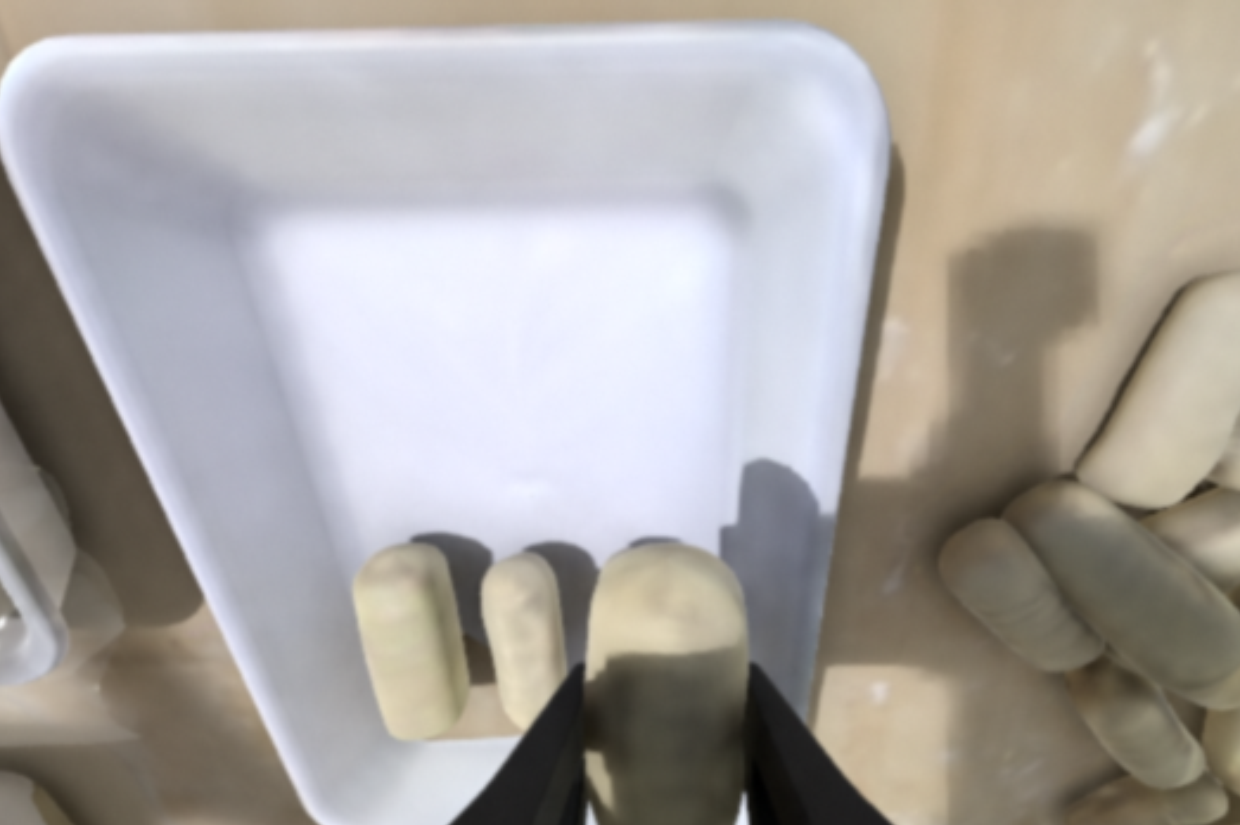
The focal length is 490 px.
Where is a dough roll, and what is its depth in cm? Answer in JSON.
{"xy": [660, 681], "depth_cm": 7.0}
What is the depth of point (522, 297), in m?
0.129
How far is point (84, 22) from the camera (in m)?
0.110
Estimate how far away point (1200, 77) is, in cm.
11.7
